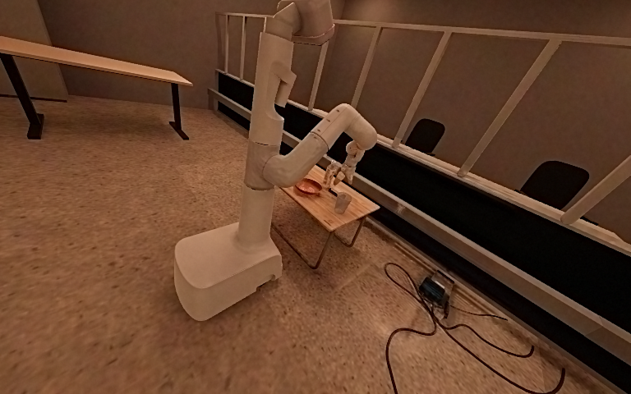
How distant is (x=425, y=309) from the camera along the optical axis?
4.569ft

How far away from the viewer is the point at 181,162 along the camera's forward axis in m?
2.190

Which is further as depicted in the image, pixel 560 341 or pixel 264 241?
pixel 560 341

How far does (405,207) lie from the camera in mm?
1736

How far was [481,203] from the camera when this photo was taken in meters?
1.538

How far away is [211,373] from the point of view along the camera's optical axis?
32.87 inches

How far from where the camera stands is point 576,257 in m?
1.259

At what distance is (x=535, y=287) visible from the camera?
126.0 centimetres

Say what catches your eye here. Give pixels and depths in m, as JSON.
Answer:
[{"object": "reddish-brown bowl", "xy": [307, 185], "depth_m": 1.505}]

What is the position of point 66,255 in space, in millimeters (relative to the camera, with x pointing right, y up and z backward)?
(-1370, -323, -1072)

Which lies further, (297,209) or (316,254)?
(297,209)

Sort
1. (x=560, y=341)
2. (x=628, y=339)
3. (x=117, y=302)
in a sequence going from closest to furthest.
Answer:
(x=117, y=302) < (x=628, y=339) < (x=560, y=341)

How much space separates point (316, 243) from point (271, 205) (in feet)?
2.579

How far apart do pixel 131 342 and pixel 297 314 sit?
753 mm

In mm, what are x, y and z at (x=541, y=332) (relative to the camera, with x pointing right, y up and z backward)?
(1671, -1007, -1446)

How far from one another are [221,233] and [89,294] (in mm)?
643

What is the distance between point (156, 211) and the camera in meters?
1.504

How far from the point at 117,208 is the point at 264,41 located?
161.7 centimetres
